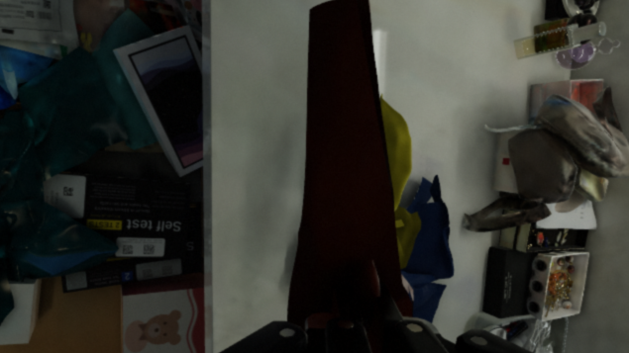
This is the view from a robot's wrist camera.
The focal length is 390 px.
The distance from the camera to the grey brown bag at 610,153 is 49.1 cm.
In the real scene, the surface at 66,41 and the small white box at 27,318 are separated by 33.7 cm, point to point.
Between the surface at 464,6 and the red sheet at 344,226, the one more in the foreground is the red sheet at 344,226.
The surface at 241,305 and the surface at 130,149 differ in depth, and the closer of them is the surface at 241,305.
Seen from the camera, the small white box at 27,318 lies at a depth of 45.3 cm.
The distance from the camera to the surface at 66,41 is 48.9 cm.
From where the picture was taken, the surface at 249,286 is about 45.2 cm away.
